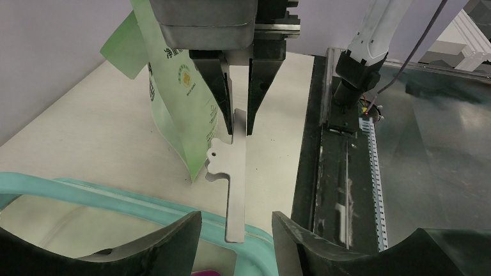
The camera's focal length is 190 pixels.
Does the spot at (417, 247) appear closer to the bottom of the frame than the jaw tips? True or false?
True.
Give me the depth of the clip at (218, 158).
19.7 centimeters.
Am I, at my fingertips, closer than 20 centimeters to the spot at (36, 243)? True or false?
False.
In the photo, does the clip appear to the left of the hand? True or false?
True.
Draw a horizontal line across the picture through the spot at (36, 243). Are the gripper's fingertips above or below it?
Above.
